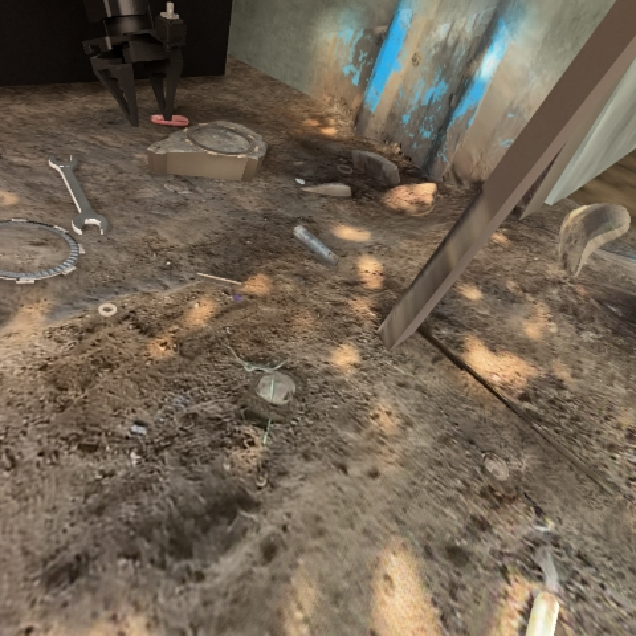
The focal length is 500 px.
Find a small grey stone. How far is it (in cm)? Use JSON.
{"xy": [276, 387], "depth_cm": 48.0}
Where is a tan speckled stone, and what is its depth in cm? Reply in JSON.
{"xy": [424, 202], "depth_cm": 89.6}
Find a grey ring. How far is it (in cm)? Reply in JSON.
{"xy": [62, 268], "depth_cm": 54.7}
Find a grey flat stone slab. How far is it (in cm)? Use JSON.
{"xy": [247, 168], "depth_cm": 81.5}
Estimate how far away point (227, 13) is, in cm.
102.7
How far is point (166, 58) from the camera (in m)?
0.633
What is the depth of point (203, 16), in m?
0.990
